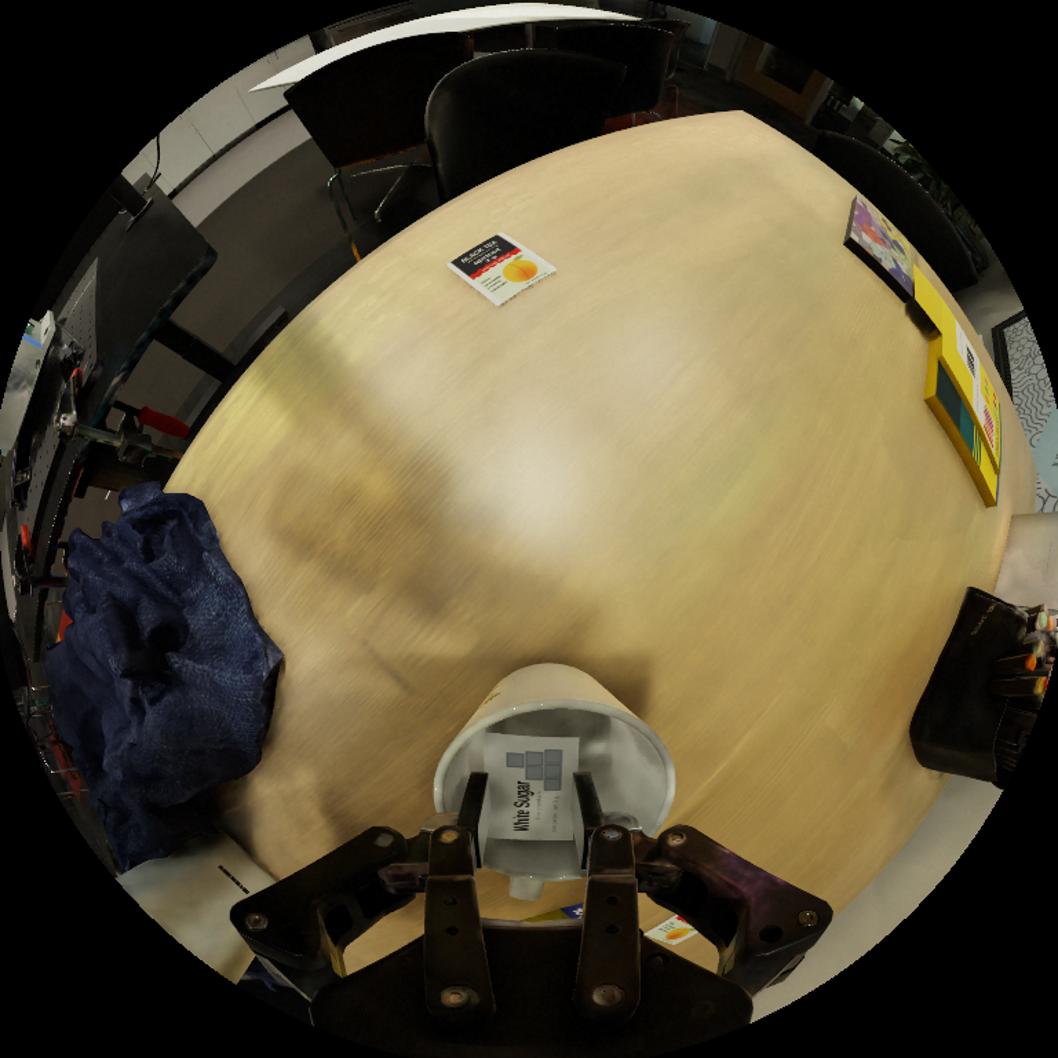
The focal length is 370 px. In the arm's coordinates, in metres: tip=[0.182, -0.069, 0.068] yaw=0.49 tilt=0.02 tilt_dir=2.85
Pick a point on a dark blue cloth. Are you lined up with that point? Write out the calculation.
Dark blue cloth: pixel (137, 606)
Where the gripper would land: (531, 721)
Gap right in the picture ≈ -0.286 m
Gap up in the picture ≈ 0.052 m
Picture right, in the arm's axes = (cos(yaw), sin(yaw)) = (cos(0.49), sin(0.49)) = (0.882, 0.471)
Picture up, in the arm's axes = (-sin(yaw), cos(yaw)) = (-0.471, 0.882)
Move = gap right × picture right + gap up × picture up = -0.286 × (0.882, 0.471) + 0.052 × (-0.471, 0.882) = (-0.277, -0.089) m
Target = tip + move = (0.182, -0.069) + (-0.277, -0.089) = (-0.095, -0.158) m
Length of the move = √((-0.277)² + (-0.089)²) = 0.291 m
Lined up (within 0.02 m)? 0.291 ≥ 0.02, so no
